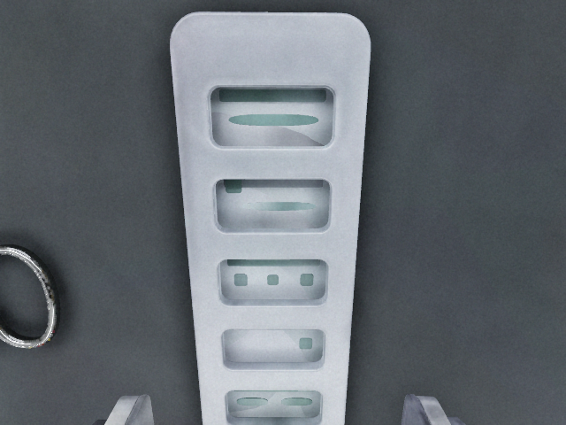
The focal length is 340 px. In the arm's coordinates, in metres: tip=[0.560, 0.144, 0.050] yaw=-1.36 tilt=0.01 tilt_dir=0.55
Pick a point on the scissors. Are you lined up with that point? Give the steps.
Scissors: pixel (50, 287)
Where the gripper would land: (279, 355)
Gap right in the picture ≈ -0.074 m
Gap up in the picture ≈ 0.025 m
Picture right, in the arm's axes = (cos(yaw), sin(yaw)) = (cos(-1.36), sin(-1.36)) = (0.209, -0.978)
Picture up, in the arm's axes = (-sin(yaw), cos(yaw)) = (0.978, 0.209)
Move = gap right × picture right + gap up × picture up = -0.074 × (0.209, -0.978) + 0.025 × (0.978, 0.209) = (0.009, 0.078) m
Target = tip + move = (0.560, 0.144) + (0.009, 0.078) = (0.569, 0.222) m
Length of the move = √(0.009² + 0.078²) = 0.079 m
Lined up (within 0.02 m)? 0.079 ≥ 0.02, so no
